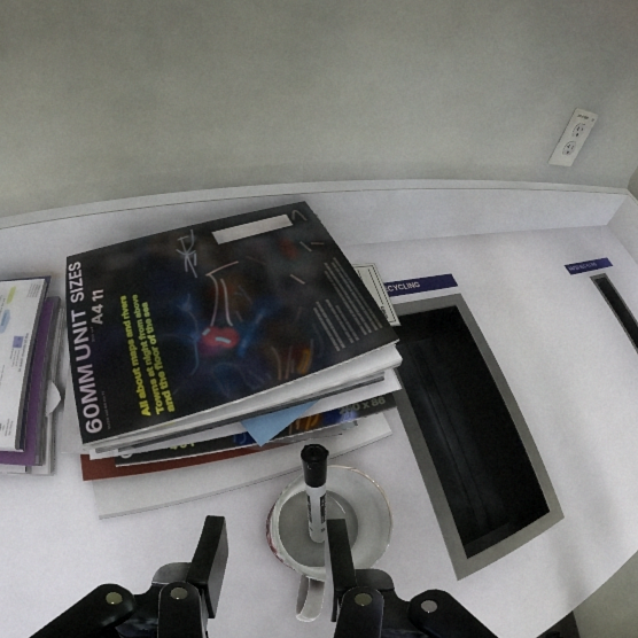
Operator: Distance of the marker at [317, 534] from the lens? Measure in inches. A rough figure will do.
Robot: 12
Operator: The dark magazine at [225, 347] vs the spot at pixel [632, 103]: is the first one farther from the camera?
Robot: No.
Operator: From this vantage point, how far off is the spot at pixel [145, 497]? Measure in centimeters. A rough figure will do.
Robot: 32
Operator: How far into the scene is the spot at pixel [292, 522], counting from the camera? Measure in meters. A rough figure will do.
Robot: 0.33
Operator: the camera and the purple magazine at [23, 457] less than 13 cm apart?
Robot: No.
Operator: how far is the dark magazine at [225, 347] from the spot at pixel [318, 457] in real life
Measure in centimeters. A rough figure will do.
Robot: 12
